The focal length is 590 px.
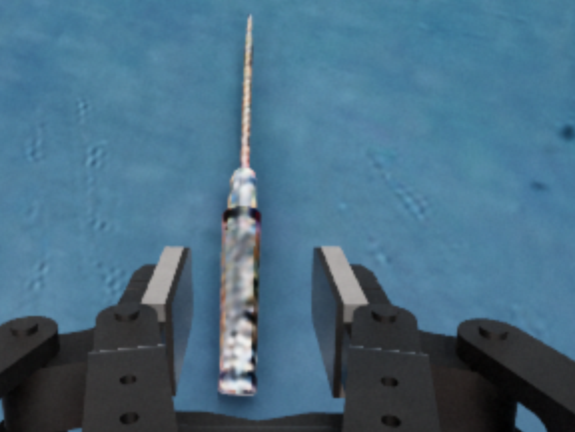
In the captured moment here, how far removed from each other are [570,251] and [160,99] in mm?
194

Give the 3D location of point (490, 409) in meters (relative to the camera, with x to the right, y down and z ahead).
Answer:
(0.035, 0.034, 0.111)

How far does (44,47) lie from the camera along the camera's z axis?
273mm

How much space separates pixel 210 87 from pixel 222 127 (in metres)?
0.02

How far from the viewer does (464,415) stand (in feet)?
0.37

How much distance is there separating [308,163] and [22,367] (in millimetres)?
187

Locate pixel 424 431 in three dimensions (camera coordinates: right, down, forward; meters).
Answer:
(0.017, 0.027, 0.078)

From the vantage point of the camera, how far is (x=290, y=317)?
245 millimetres

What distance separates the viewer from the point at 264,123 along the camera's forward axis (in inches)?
10.79

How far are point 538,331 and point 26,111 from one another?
0.24m

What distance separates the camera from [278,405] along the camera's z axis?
233 millimetres

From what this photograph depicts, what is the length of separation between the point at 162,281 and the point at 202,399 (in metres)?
0.11

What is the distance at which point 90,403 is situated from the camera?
79 mm

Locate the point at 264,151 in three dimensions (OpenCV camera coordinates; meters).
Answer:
(-0.012, -0.030, 0.269)

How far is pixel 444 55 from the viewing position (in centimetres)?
30.0

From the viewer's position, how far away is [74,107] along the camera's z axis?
26.4 cm

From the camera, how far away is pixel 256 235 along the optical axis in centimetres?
24.1
